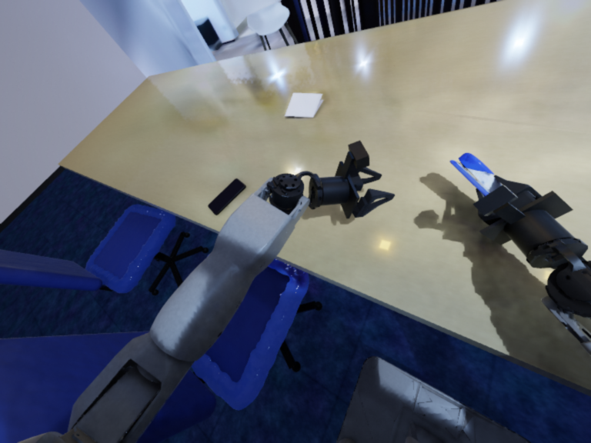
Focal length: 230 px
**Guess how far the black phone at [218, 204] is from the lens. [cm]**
about 83.6 centimetres

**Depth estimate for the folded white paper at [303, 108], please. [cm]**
about 94.4 centimetres

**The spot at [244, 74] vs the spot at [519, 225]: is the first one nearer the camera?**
nope

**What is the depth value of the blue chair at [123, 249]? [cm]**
about 144.9 centimetres

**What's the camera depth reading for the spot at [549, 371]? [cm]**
about 34.9 centimetres

